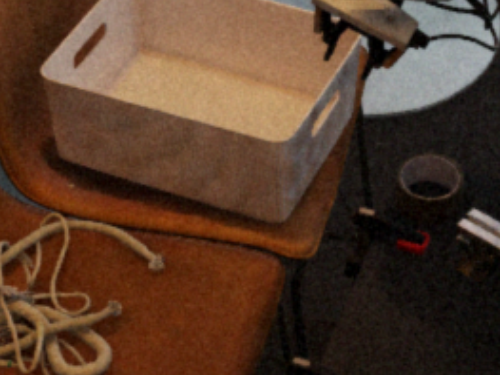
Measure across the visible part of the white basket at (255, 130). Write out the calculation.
True size ≈ 42.1 cm
Edges: (58, 47), (341, 132)
Size in the image = √((341 − 58)² + (132 − 47)²) = 295 px
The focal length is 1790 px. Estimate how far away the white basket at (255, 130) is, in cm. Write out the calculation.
Distance from the camera = focal length × true size / size in the image = 1790 × 42.1 / 295 = 255.5 cm
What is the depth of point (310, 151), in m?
2.471
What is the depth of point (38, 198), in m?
2.514
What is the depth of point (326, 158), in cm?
260.0
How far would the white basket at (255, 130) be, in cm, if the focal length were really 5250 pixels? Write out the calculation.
Distance from the camera = focal length × true size / size in the image = 5250 × 42.1 / 295 = 749.2 cm
